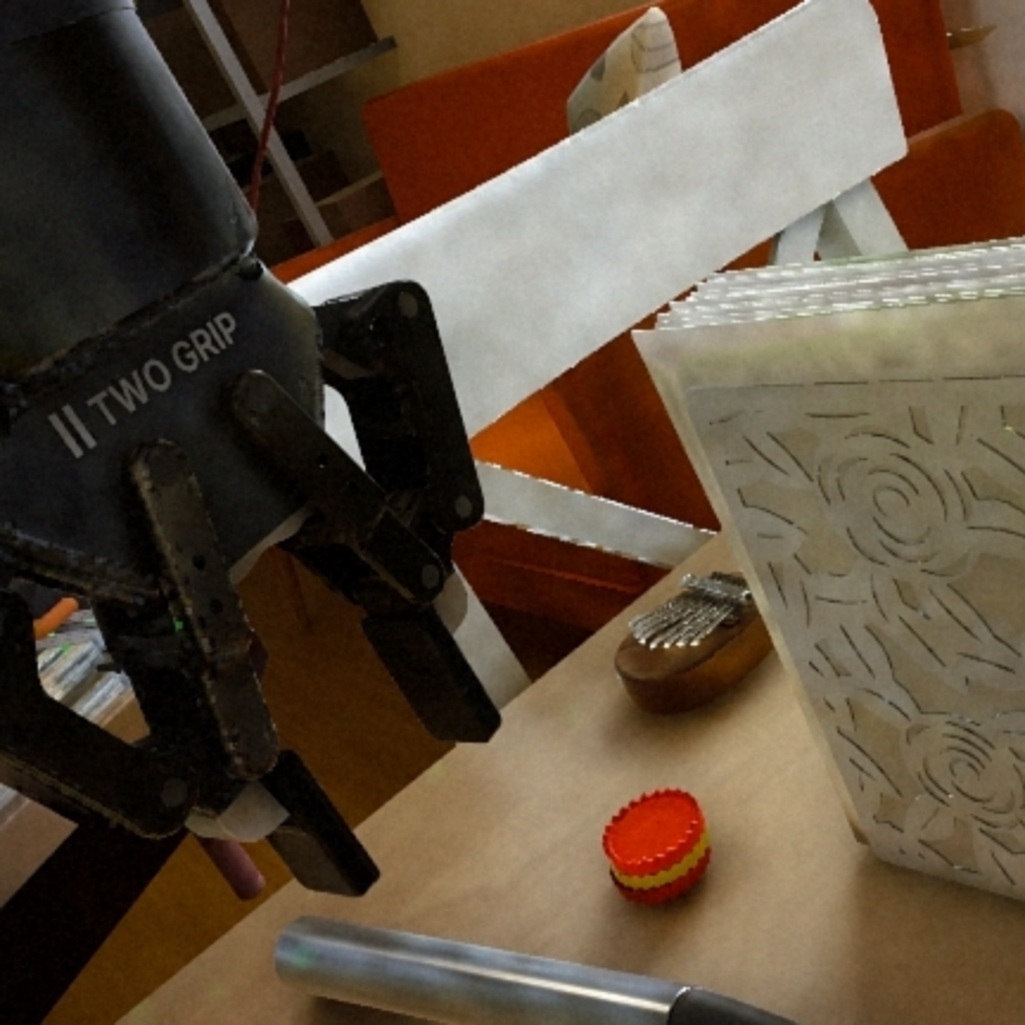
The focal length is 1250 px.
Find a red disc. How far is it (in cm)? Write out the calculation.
Pixel: (663, 817)
Edges: (607, 855), (699, 809)
Span in pixels = sqrt((699 - 607)^2 + (855 - 809)^2) = 103 px
Physical span ≈ 3.1 cm
Distance from the camera = focal length * physical span / span in pixels = 1250 * 3.1 / 103 = 37.6 cm
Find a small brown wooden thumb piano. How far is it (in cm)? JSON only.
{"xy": [691, 665], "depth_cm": 44.6}
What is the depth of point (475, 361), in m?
0.57
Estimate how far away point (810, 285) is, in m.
0.27
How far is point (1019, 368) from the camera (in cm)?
22.9
